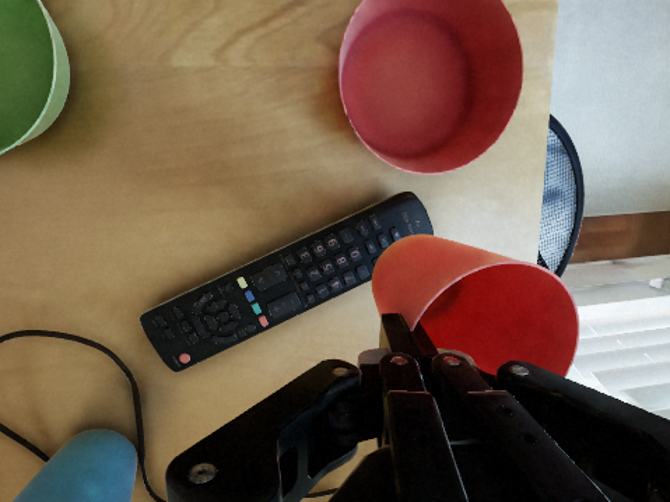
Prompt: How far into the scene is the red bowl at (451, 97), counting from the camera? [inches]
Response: roughly 11.5 inches

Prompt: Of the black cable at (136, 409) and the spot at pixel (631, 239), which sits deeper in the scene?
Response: the spot at pixel (631, 239)

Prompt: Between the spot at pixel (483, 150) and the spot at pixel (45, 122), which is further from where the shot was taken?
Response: the spot at pixel (483, 150)

